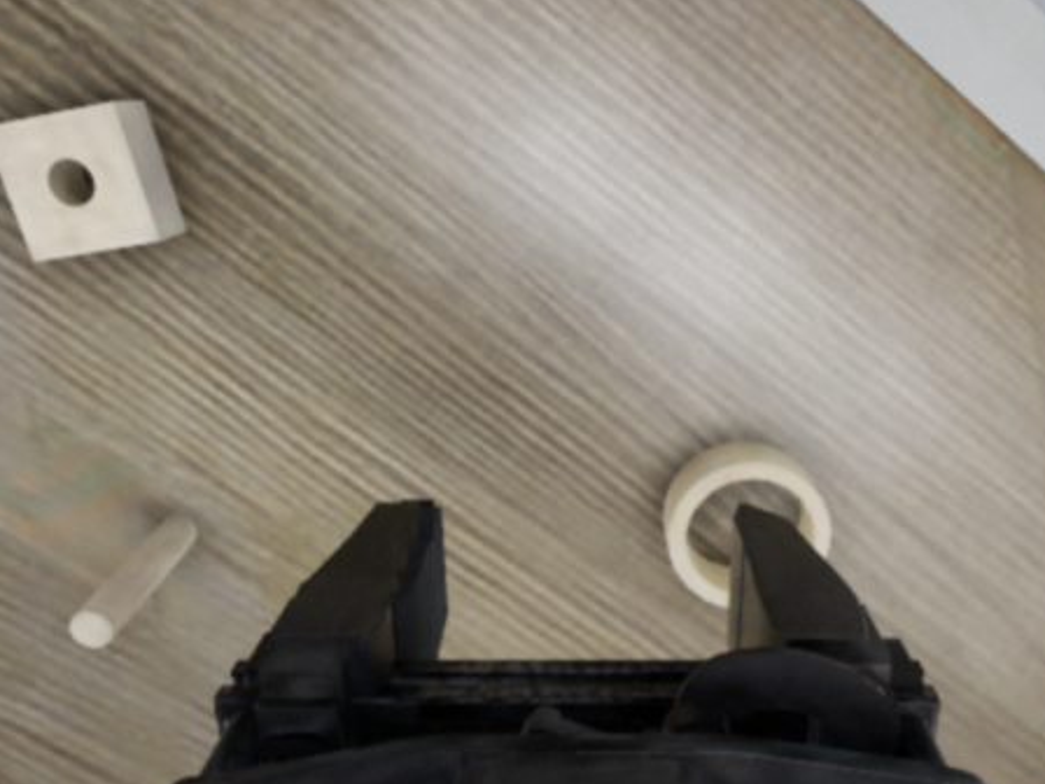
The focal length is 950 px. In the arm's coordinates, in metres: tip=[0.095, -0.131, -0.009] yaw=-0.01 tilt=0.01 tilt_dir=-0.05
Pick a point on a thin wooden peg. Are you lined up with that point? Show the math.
Thin wooden peg: at (141, 570)
Where the gripper would land: (585, 432)
Gap right in the image ≈ -0.103 m
Gap up in the image ≈ -0.023 m
Image right, in the arm's axes = (cos(yaw), sin(yaw)) = (cos(-0.01), sin(-0.01)) = (1.000, -0.010)
Image up, in the arm's axes = (-sin(yaw), cos(yaw)) = (0.010, 1.000)
Move = gap right * image right + gap up * image up = -0.103 * (1.000, -0.010) + (-0.023) * (0.010, 1.000) = (-0.103, -0.022) m
Goal = tip + move = (0.095, -0.131) + (-0.103, -0.022) = (-0.008, -0.153) m
Length of the move = sqrt((-0.103)^2 + (-0.022)^2) = 0.105 m
Lined up (within 0.02 m)? 0.105 >= 0.02, so no
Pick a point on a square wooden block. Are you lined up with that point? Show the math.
Square wooden block: at (52, 155)
Where the gripper would land: (585, 432)
Gap right in the image ≈ -0.112 m
Gap up in the image ≈ 0.069 m
Image right, in the arm's axes = (cos(yaw), sin(yaw)) = (cos(-0.01), sin(-0.01)) = (1.000, -0.010)
Image up, in the arm's axes = (-sin(yaw), cos(yaw)) = (0.010, 1.000)
Move = gap right * image right + gap up * image up = -0.112 * (1.000, -0.010) + 0.069 * (0.010, 1.000) = (-0.111, 0.070) m
Goal = tip + move = (0.095, -0.131) + (-0.111, 0.070) = (-0.016, -0.061) m
Length of the move = sqrt((-0.111)^2 + 0.070^2) = 0.131 m
Lined up (within 0.02 m)? 0.131 >= 0.02, so no
